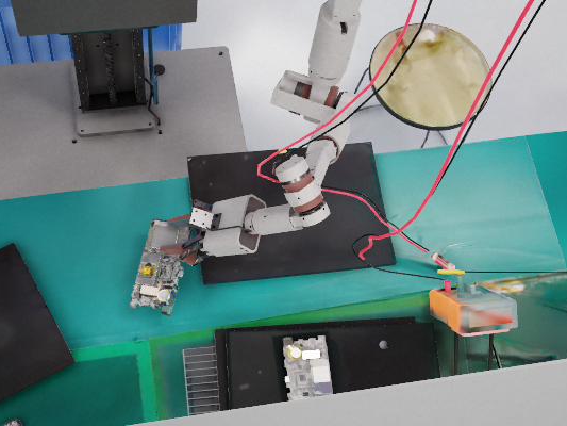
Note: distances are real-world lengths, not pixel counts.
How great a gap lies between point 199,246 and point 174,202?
223mm

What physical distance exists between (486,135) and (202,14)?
87.2 cm

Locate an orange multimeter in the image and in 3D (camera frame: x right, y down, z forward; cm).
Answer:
[455,311], at (27.0, 15.4, 156.9)

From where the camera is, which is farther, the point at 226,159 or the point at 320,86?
the point at 226,159

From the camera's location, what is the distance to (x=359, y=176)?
1.83m

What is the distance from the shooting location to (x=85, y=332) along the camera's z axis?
5.453ft

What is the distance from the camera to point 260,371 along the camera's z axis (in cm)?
161.9

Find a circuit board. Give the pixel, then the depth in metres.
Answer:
(162, 292), 1.644 metres

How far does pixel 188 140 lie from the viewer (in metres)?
2.23

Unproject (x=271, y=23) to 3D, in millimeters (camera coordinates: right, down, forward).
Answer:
(-33, -540, 2872)

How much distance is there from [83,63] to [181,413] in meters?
0.80

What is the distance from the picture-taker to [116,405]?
1597 mm

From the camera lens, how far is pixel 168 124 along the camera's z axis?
2.25m

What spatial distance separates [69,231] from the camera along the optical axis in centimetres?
173.8

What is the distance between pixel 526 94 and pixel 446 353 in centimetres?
136.4

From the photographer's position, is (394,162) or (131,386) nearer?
(131,386)

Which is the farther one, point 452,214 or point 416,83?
point 416,83

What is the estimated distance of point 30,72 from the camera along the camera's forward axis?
2269 millimetres

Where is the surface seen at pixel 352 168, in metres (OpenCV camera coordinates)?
(0.126, -0.081, 1.835)
